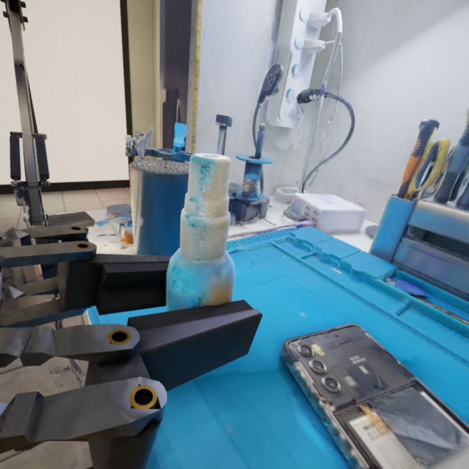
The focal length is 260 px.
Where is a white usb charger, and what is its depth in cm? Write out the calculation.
Pixel: (325, 220)
Edge pixels: (290, 207), (364, 219)
Apparent span = √((364 − 290)² + (219 − 207)²) = 75 px
Physical span ≈ 12.0 cm
Depth = focal length × physical span / apparent span = 260 × 12.0 / 75 = 41.6 cm
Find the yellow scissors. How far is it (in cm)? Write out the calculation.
Pixel: (436, 167)
Edge pixels: (419, 164), (439, 175)
Apparent span = √((439 − 419)² + (175 − 164)²) = 23 px
Physical span ≈ 2.3 cm
Depth = focal length × physical span / apparent span = 260 × 2.3 / 23 = 26.0 cm
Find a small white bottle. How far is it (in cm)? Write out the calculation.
Pixel: (215, 282)
Edge pixels: (166, 279), (234, 279)
Apparent span = 234 − 166 = 68 px
Physical span ≈ 3.0 cm
Depth = focal length × physical span / apparent span = 260 × 3.0 / 68 = 11.5 cm
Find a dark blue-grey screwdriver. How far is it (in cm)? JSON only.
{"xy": [444, 189], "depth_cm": 27.1}
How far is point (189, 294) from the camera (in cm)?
10.7
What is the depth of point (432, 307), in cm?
23.6
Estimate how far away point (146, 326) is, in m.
0.087
